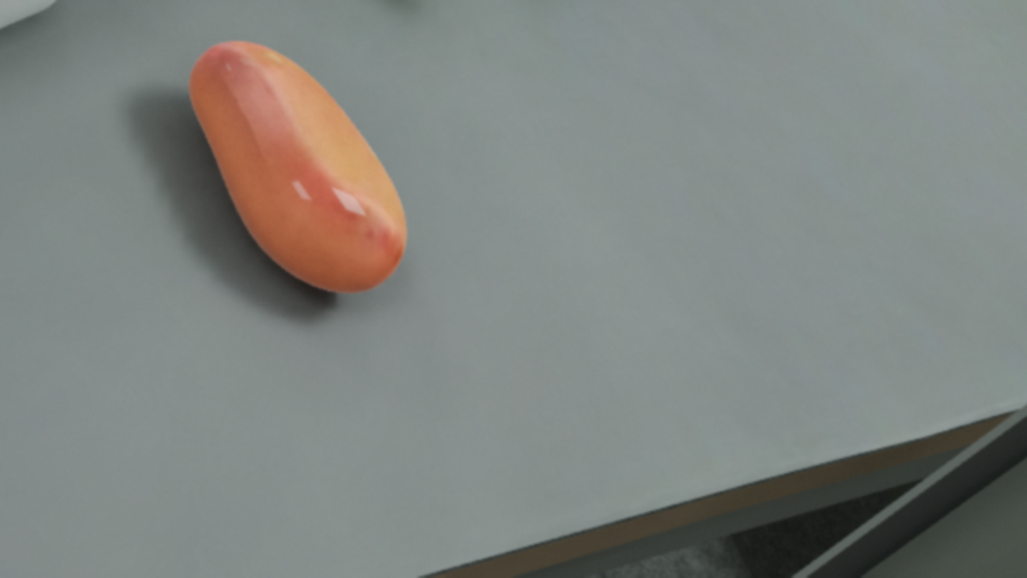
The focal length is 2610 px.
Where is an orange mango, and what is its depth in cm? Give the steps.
Pixel: (321, 192)
Edge pixels: (213, 46), (374, 287)
Span in pixels = sqrt((374 - 213)**2 + (287 - 46)**2) = 290 px
Real span ~ 12.6 cm
Depth = focal length * real span / span in pixels = 2610 * 12.6 / 290 = 113.4 cm
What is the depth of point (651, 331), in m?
1.27
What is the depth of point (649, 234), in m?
1.32
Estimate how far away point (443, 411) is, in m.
1.15
